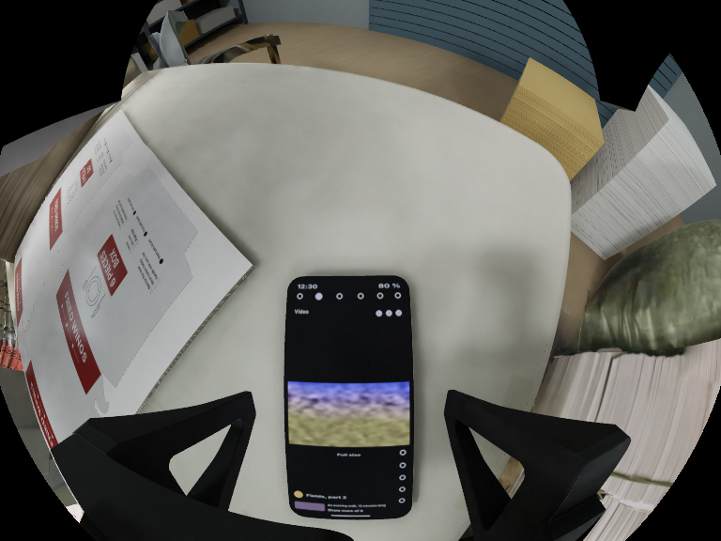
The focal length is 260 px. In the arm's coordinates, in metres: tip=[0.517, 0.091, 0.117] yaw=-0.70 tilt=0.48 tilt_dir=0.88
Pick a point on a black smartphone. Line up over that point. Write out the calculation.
Black smartphone: pixel (333, 454)
Where the gripper would land: (350, 396)
Offset right in the image ≈ -0.010 m
Offset up in the image ≈ -0.037 m
Image right, in the arm's axes = (cos(yaw), sin(yaw)) = (cos(-0.70), sin(-0.70)) = (0.765, -0.644)
Image up, in the arm's axes = (-sin(yaw), cos(yaw)) = (0.644, 0.765)
Move = offset right × image right + offset up × image up = -0.010 × (0.765, -0.644) + (-0.037) × (0.644, 0.765) = (-0.031, -0.022) m
New position = tip + move = (0.517, 0.091) + (-0.031, -0.022) = (0.486, 0.069) m
Distance to move = √((-0.031)² + (-0.022)²) = 0.038 m
Already lined up (within 0.02 m)? 0.038 ≥ 0.02, so no
